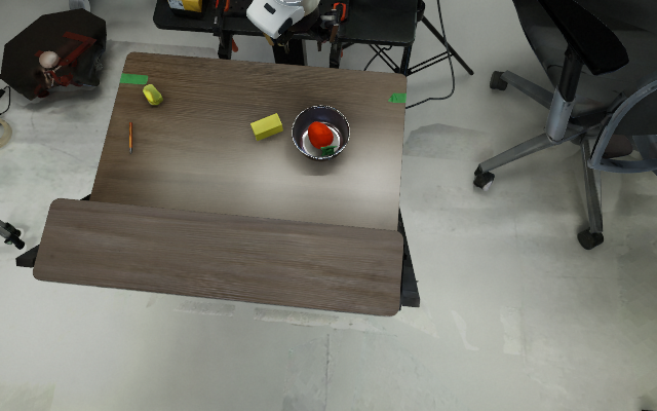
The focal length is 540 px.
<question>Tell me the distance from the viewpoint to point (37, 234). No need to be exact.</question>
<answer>1.8m.</answer>
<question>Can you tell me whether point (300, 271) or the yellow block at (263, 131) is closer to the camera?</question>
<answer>Point (300, 271).</answer>
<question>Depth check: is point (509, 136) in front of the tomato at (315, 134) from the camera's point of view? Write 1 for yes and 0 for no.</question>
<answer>0</answer>
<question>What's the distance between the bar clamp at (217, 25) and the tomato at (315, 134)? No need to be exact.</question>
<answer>0.3m.</answer>
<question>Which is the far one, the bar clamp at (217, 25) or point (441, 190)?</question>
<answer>Point (441, 190).</answer>
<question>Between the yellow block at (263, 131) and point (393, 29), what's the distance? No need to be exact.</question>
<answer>0.4m.</answer>
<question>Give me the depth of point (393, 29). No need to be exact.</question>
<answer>1.2m.</answer>
